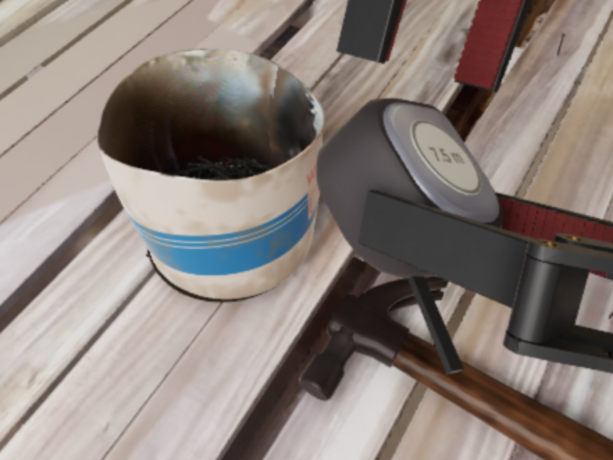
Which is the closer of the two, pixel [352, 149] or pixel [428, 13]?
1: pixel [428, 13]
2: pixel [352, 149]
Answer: 2
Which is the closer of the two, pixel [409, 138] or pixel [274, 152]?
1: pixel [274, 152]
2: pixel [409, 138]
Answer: 2
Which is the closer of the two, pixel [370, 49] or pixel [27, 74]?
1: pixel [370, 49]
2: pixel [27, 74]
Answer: 1
